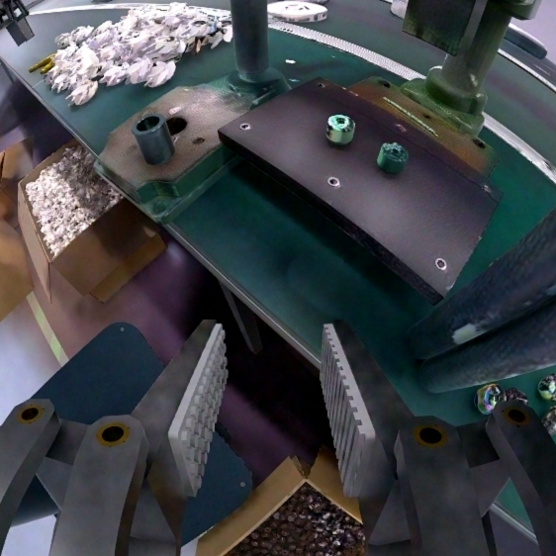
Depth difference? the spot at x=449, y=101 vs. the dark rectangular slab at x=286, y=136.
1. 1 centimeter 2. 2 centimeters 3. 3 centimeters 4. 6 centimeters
3.
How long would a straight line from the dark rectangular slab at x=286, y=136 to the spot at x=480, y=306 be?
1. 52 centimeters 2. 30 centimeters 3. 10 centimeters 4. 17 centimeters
4.
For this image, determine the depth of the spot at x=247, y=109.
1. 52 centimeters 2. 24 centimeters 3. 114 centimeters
2.
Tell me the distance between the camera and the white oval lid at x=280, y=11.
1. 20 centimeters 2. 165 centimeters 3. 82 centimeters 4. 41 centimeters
4.
